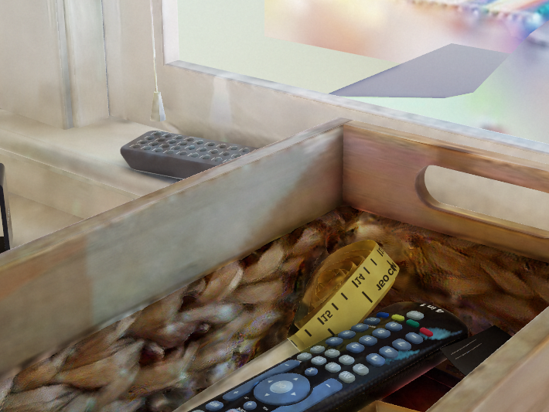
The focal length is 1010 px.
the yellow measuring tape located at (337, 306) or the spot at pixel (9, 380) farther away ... yellow measuring tape located at (337, 306)
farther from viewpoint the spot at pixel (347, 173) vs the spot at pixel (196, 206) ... spot at pixel (347, 173)
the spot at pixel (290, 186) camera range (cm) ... 51
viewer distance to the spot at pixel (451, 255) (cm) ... 52
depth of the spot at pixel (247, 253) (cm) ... 50
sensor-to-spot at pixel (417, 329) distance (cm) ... 48
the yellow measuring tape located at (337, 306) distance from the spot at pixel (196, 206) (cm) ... 9
